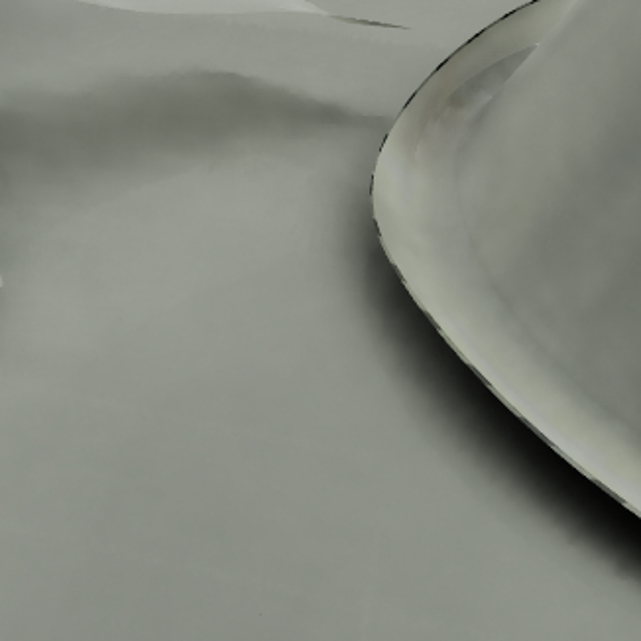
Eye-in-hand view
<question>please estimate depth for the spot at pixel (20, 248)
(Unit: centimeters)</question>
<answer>Roughly 14.3 centimeters from the viewpoint.</answer>
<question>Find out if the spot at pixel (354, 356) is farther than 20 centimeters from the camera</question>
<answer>no</answer>
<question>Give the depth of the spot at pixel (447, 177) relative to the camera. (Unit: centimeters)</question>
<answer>I'd say 15.5 centimeters.</answer>
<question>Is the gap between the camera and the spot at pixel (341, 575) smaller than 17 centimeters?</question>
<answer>yes</answer>
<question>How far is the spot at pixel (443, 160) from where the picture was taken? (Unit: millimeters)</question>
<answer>Depth: 159 millimeters.</answer>
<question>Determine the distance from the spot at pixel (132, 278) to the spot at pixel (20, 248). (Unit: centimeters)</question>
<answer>That's roughly 1.5 centimeters.</answer>
